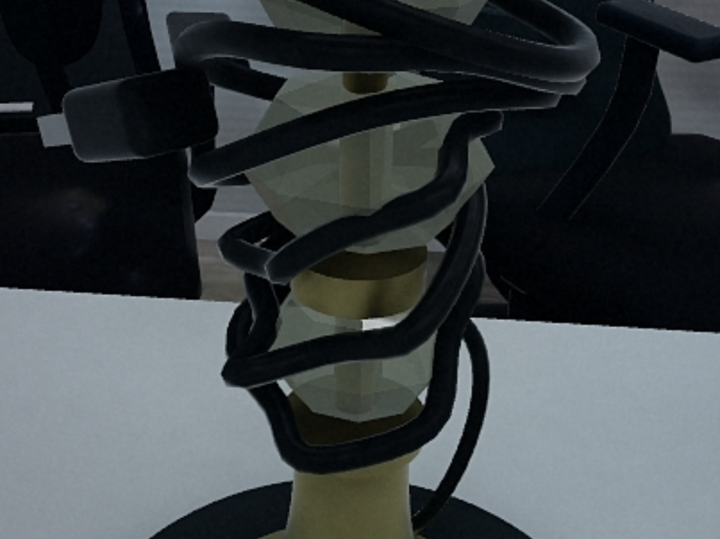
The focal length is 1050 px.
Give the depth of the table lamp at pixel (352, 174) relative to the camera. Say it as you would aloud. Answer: One hundred seventy-five millimetres.
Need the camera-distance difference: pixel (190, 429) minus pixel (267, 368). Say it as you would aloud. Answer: One hundred sixty-five millimetres.
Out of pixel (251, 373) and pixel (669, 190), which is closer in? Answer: Pixel (251, 373).
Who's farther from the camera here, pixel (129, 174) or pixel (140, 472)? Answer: Pixel (129, 174).
